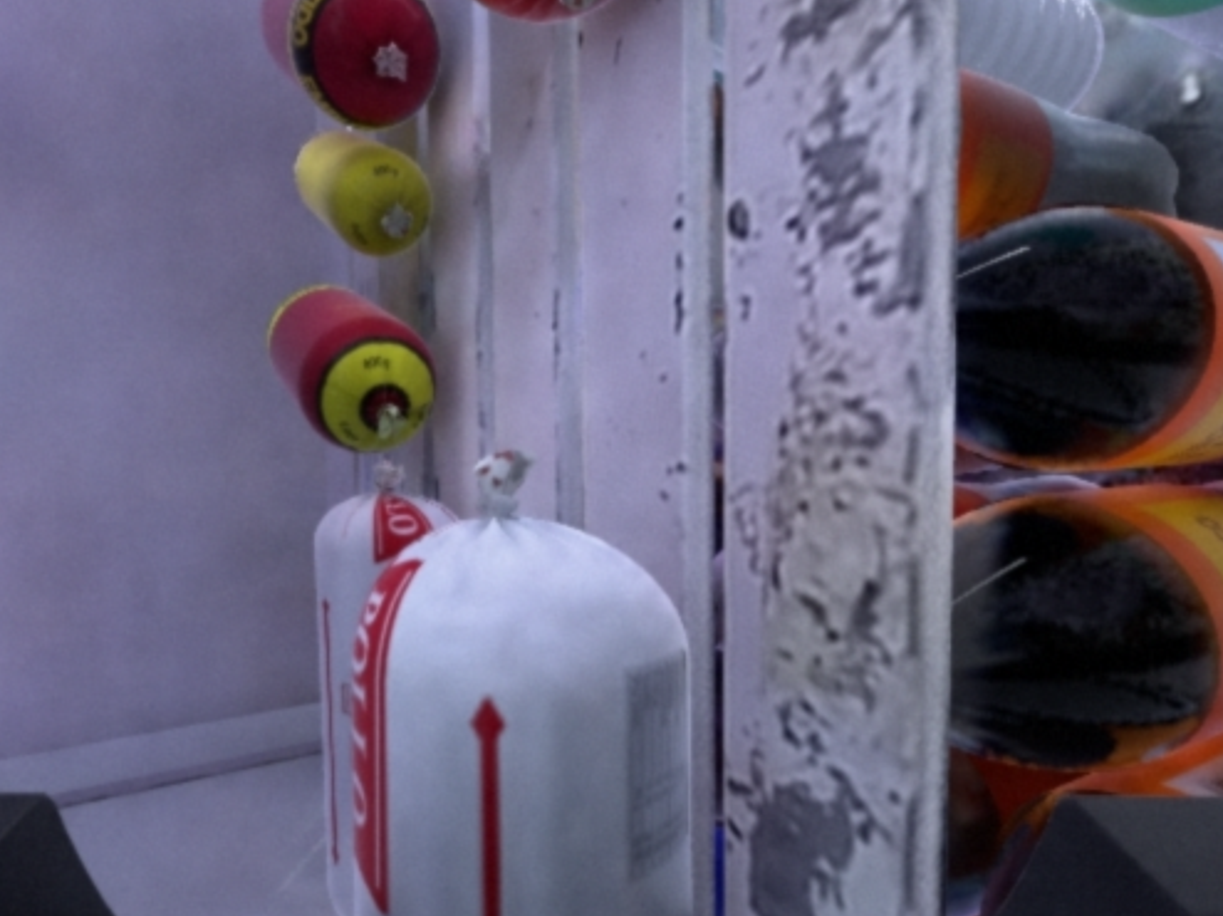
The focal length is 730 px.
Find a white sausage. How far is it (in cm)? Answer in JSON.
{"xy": [508, 647], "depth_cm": 11.1}
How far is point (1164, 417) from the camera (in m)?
0.217
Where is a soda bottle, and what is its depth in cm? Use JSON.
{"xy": [1177, 617], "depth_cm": 20.8}
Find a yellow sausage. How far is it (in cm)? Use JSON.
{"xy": [362, 184], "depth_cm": 30.6}
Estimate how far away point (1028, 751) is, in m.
0.212
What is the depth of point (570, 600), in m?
0.116
